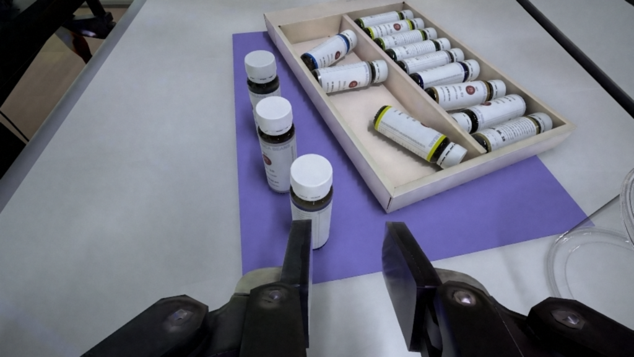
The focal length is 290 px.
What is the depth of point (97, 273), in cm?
19.4
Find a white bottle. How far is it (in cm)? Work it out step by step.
Position in the image: (423, 141)
Edges: (377, 112), (442, 151)
Span in the image = sqrt((442 - 377)**2 + (151 - 112)**2) = 76 px
True span ~ 6.3 cm
Depth = focal length * true span / span in the image = 290 * 6.3 / 76 = 24.0 cm
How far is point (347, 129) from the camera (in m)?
0.235
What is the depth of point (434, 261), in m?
0.201
